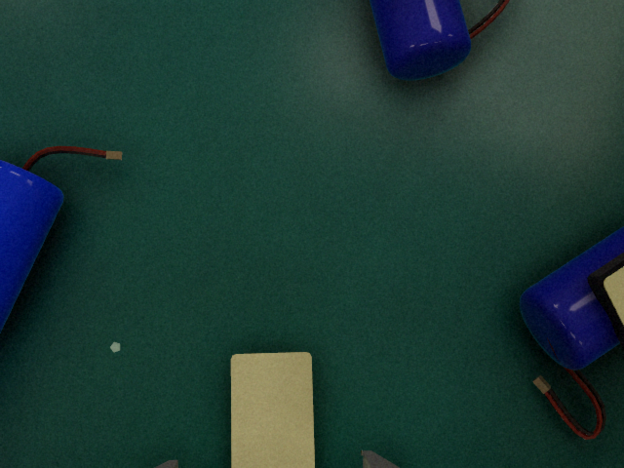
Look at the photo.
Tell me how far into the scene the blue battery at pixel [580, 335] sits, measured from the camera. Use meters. 0.127 m.
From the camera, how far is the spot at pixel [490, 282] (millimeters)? 147 mm.
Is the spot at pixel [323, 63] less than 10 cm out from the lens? No.
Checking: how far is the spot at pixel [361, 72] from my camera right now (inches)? 6.1 in.
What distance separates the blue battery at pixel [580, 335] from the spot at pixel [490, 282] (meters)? 0.024 m.
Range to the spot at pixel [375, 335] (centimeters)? 14.4 cm.
